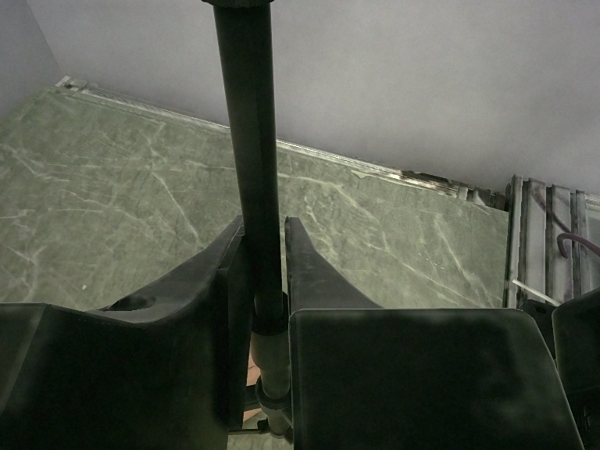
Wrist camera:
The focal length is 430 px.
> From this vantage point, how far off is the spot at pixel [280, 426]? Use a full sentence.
The spot at pixel [280, 426] lies at roughly 25.0 cm from the camera.
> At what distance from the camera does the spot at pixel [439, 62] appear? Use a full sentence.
The camera sees the spot at pixel [439, 62] at a depth of 49.3 cm.
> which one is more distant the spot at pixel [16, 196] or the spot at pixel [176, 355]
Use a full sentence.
Of the spot at pixel [16, 196] and the spot at pixel [176, 355], the camera is farther from the spot at pixel [16, 196].
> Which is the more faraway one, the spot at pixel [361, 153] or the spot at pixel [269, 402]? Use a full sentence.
Between the spot at pixel [361, 153] and the spot at pixel [269, 402], the greater distance from the camera belongs to the spot at pixel [361, 153].
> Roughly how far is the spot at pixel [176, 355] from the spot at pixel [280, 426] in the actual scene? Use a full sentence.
The distance separating the spot at pixel [176, 355] and the spot at pixel [280, 426] is roughly 20.8 cm.
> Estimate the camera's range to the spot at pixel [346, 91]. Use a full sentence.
The spot at pixel [346, 91] appears at a camera distance of 56.2 cm.
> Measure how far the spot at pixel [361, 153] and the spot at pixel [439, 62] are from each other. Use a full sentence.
The vector from the spot at pixel [361, 153] to the spot at pixel [439, 62] has a length of 18.2 cm.
